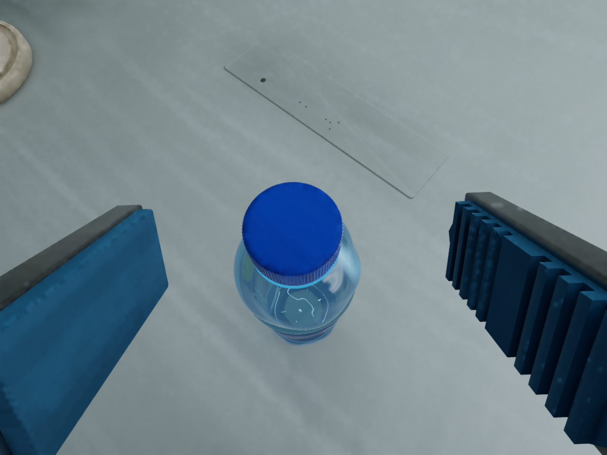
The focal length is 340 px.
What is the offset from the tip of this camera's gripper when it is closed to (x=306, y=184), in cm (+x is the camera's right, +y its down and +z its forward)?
(0.1, -2.2, 5.9)

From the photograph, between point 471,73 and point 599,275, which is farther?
point 471,73

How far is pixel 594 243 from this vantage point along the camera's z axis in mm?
351

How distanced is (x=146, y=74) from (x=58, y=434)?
0.49 metres

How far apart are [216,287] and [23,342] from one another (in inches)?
12.02

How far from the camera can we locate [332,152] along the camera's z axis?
0.40 metres

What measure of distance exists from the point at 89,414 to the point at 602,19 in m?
0.77

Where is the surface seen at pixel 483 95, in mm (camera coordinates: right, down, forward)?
(224, -165, 426)

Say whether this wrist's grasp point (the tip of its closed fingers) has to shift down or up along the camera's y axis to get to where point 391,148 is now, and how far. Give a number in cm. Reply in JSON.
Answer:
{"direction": "up", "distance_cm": 9.6}

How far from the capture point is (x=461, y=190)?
0.38 m

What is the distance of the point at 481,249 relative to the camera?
68mm

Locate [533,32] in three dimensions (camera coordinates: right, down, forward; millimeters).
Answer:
(312, -264, 465)

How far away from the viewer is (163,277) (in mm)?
85

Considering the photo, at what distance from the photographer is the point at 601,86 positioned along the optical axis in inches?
16.85

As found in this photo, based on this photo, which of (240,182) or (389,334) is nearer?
(389,334)

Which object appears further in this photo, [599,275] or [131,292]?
[131,292]

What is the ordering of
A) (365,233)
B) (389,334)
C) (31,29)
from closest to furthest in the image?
(389,334), (365,233), (31,29)

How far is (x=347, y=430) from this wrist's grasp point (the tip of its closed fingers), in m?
0.27

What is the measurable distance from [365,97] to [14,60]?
45.4 cm

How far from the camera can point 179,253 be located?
0.35m

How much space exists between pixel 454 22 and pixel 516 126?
0.18 m

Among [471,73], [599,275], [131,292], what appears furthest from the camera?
[471,73]

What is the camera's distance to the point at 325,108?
0.42 meters

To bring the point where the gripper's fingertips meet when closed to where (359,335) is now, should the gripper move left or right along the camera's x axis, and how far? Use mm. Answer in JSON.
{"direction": "right", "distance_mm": 52}

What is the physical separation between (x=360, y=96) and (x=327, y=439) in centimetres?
37.4

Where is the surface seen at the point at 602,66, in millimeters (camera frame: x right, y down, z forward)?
(384, -207, 441)

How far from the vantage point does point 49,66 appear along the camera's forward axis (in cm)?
45.8
